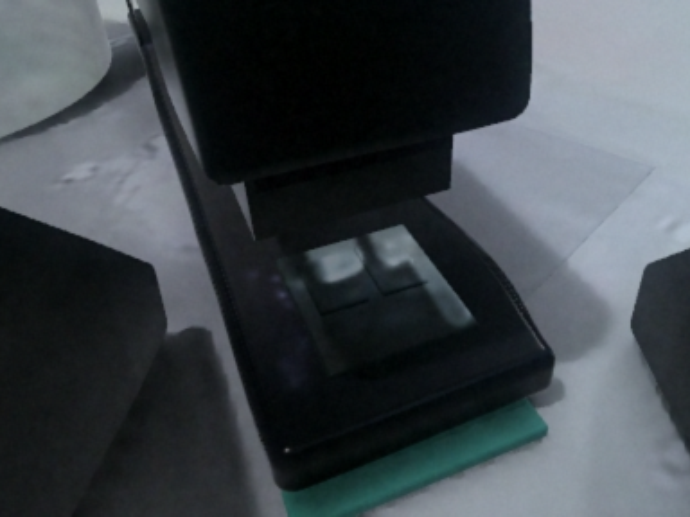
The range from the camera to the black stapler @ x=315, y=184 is 6.9 cm.
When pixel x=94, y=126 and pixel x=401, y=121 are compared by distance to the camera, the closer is pixel x=401, y=121.
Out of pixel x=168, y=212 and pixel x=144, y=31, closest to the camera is pixel x=168, y=212.
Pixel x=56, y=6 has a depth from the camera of 15.8 cm.
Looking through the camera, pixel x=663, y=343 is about 8.3 cm away.
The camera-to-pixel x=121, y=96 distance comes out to 17.1 cm.
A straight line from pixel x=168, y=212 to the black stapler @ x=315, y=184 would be 6.8 cm long.
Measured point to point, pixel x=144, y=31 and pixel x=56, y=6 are 2.6 cm apart.
